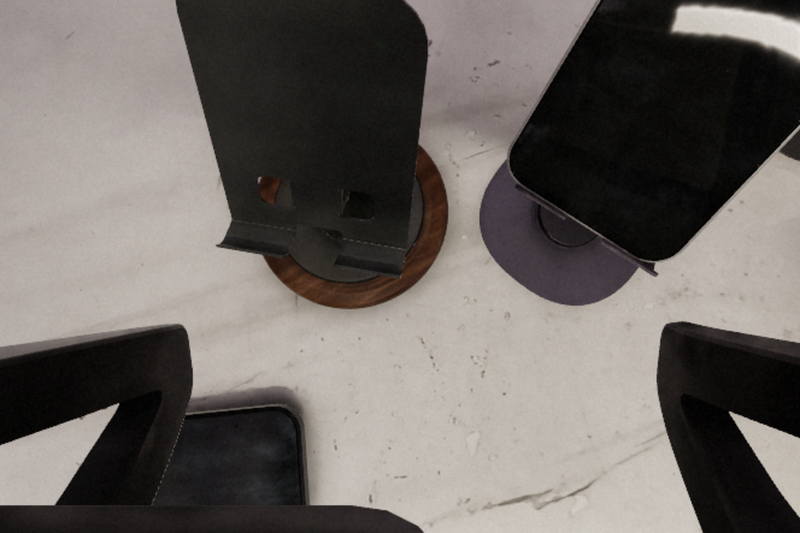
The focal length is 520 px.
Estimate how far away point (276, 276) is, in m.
0.251
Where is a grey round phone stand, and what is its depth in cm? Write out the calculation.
Position in the image: (541, 260)
Edge pixels: (481, 199), (614, 292)
Size in pixels = √((614 - 481)² + (292 - 199)²) = 162 px
True size ≈ 7.8 cm
Depth = focal length × true size / size in pixels = 520 × 7.8 / 162 = 25.0 cm
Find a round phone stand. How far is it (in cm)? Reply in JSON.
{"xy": [339, 160], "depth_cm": 17.2}
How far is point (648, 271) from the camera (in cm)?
18.4
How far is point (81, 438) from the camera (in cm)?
24.4
